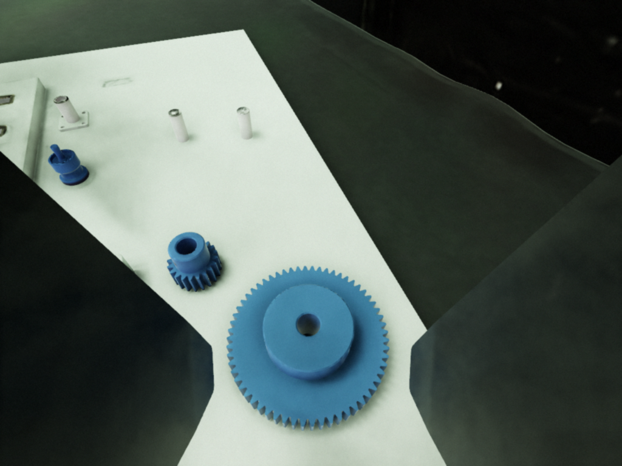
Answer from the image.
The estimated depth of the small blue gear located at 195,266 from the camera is 6 in.
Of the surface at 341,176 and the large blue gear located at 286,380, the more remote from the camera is the surface at 341,176.
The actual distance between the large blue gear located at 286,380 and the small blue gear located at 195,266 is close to 2 in.
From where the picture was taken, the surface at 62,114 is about 9 in away.
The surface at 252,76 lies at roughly 10 in from the camera.
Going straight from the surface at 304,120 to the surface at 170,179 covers 4 in.
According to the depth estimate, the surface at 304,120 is 10 in from the camera.
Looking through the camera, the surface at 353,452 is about 5 in away.
